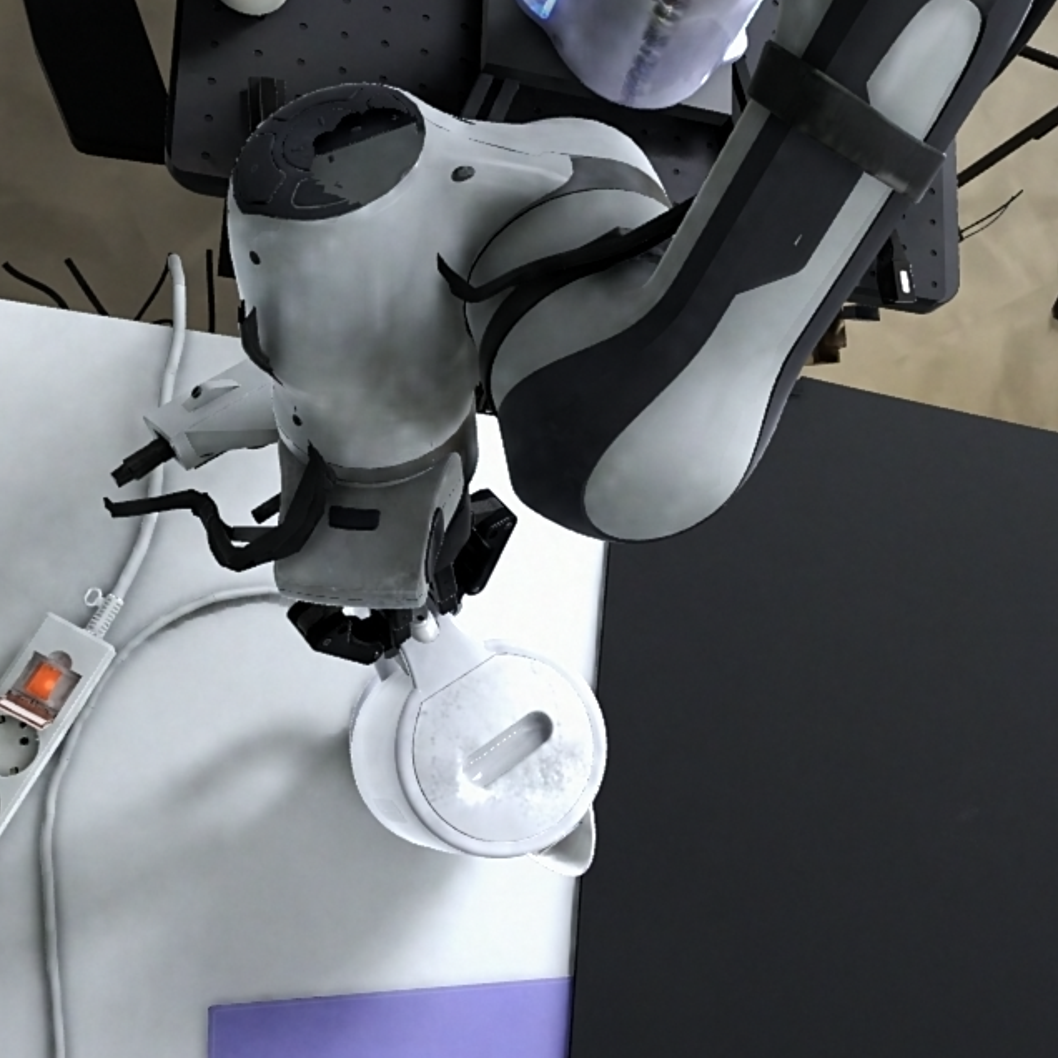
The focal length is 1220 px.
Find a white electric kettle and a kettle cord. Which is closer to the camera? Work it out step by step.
White electric kettle: at (444, 729), depth ≈ 66.8 cm
Kettle cord: at (210, 598), depth ≈ 83.2 cm
Depths: 66.8 < 83.2
Closer: white electric kettle
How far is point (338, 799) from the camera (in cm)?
85.2
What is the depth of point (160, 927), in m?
0.803
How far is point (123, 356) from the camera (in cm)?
85.3
